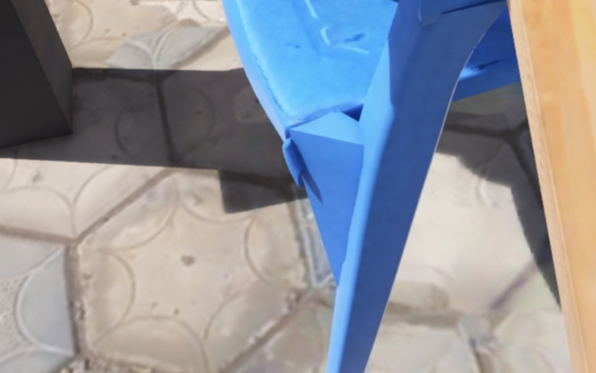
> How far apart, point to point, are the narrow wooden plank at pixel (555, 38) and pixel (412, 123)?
Best guess: 158 mm.
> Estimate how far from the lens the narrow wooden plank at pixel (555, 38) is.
440 mm or so.
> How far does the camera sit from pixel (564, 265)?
Pixel (564, 265) sits about 409 mm away.
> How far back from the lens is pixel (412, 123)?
588 mm, roughly.
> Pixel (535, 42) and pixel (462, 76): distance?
Looks like 216 mm.
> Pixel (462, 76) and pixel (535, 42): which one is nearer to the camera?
That would be pixel (535, 42).
